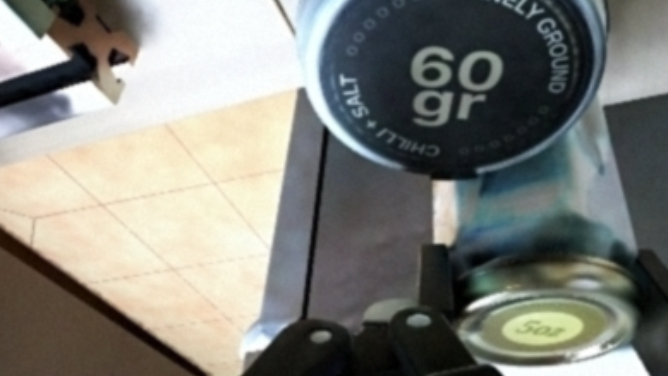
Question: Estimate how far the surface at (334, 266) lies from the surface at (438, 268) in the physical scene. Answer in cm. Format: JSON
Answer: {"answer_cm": 35.0}

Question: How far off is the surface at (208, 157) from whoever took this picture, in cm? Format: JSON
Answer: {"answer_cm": 165.2}

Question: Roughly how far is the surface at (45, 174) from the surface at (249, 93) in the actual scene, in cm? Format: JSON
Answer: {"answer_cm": 163.9}

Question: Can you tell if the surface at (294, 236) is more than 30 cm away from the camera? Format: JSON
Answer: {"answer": true}

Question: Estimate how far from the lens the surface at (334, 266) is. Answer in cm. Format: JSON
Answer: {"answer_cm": 48.9}

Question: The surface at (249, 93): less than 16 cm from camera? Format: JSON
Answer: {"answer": false}

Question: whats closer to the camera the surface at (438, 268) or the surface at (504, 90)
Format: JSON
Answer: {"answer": "surface at (504, 90)"}

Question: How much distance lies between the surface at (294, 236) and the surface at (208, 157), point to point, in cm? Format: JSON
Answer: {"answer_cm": 116.8}

